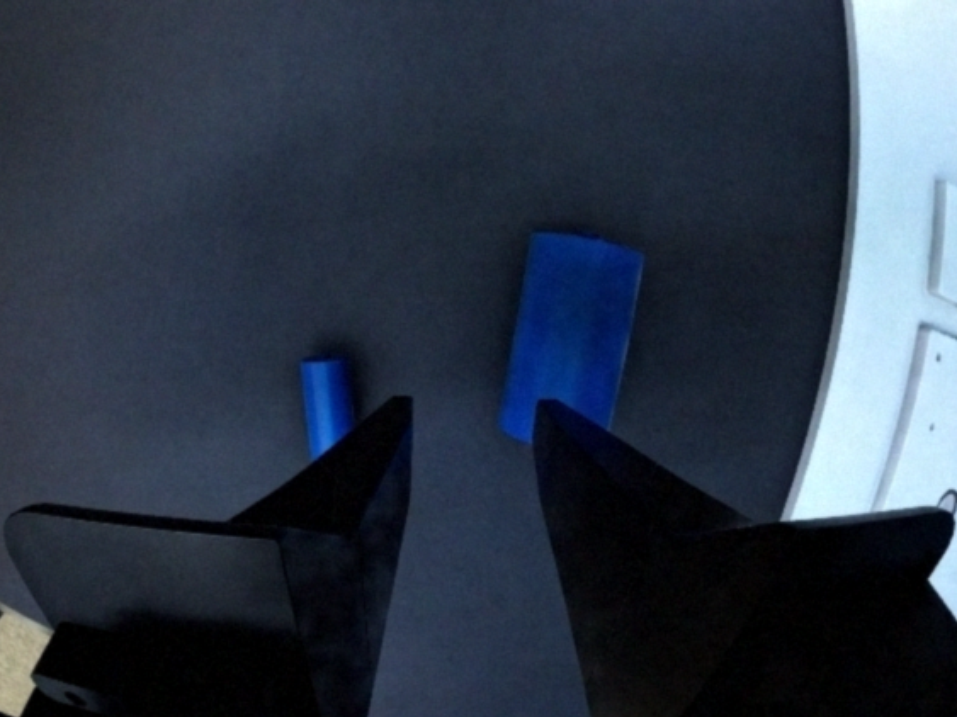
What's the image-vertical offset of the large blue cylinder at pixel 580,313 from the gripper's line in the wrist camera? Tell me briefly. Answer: 0.013 meters up relative to the gripper axis.
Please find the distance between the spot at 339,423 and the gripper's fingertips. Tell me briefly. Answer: About 0.062 meters.
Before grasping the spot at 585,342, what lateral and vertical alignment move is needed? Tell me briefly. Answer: Move 0.031 meters to the right and 0.006 meters up.
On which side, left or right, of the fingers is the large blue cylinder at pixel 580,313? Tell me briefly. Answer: That's right.
